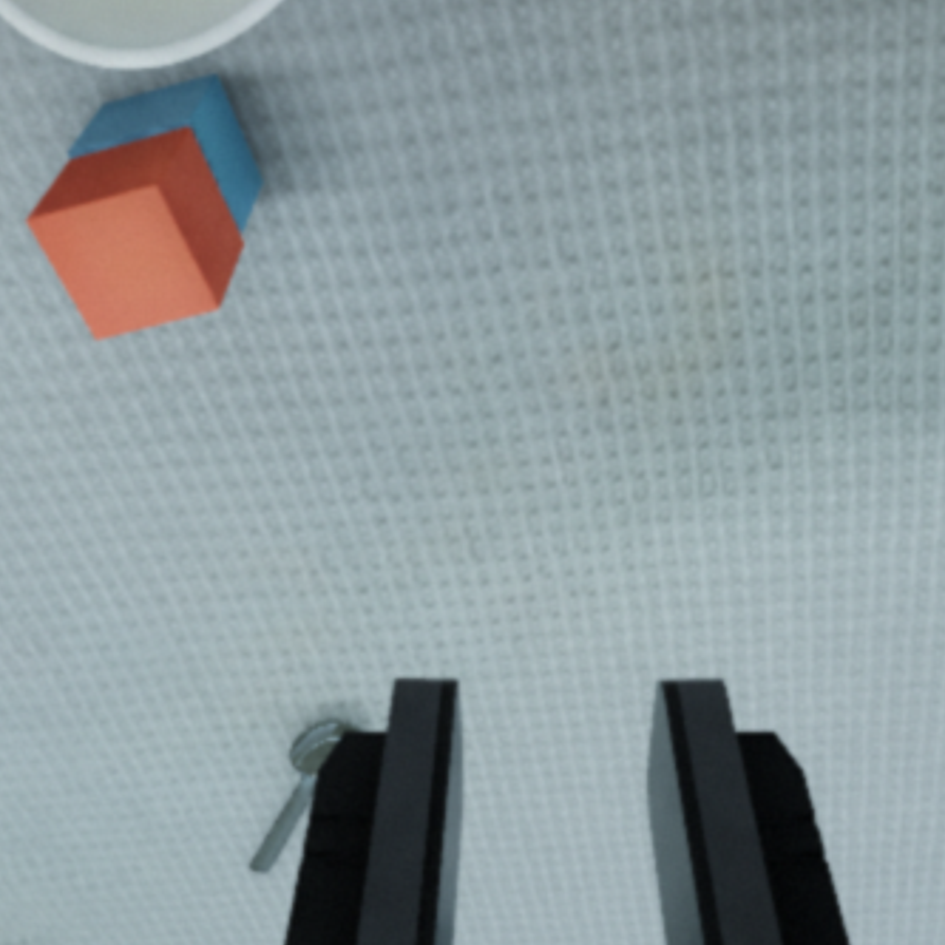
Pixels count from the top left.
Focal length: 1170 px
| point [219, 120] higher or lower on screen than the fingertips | Higher. |
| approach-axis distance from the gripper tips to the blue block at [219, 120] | 0.231 m. |
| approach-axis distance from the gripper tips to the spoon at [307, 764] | 0.243 m. |
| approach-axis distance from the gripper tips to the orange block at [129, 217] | 0.176 m. |
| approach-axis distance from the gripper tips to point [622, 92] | 0.245 m. |
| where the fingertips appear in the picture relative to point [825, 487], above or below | Below. |
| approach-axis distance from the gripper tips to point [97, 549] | 0.247 m. |
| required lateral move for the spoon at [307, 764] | Left. |
